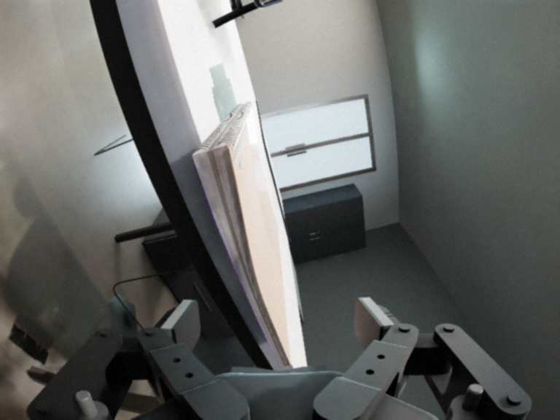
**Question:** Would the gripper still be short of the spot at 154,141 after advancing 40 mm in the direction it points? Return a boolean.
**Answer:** True

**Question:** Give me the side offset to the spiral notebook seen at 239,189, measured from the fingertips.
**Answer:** Left 20 mm.

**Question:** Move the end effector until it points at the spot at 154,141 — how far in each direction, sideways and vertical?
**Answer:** Left 93 mm, up 106 mm.

